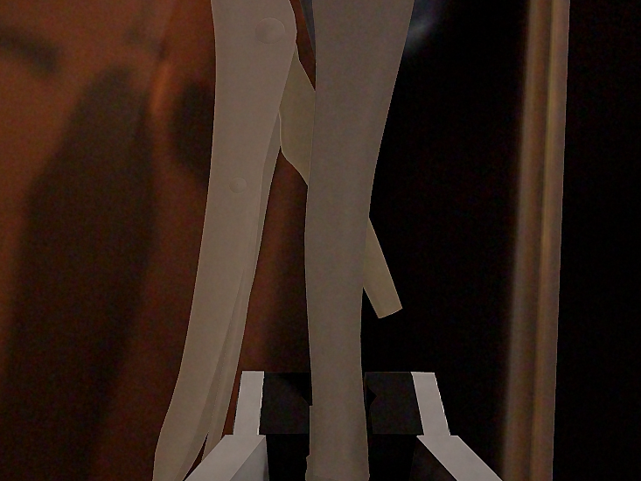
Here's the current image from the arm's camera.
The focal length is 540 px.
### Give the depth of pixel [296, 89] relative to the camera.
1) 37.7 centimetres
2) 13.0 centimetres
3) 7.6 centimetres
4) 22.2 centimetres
2)

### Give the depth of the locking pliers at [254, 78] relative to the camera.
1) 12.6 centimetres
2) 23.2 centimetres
1)

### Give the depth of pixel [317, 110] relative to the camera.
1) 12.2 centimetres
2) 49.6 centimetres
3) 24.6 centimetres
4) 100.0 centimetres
1)

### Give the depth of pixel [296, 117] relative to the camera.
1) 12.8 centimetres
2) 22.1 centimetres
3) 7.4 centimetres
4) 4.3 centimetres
1)

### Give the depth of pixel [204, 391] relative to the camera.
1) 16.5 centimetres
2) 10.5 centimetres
2)

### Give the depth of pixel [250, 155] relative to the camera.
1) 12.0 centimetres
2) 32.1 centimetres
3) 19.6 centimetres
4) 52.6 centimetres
1)

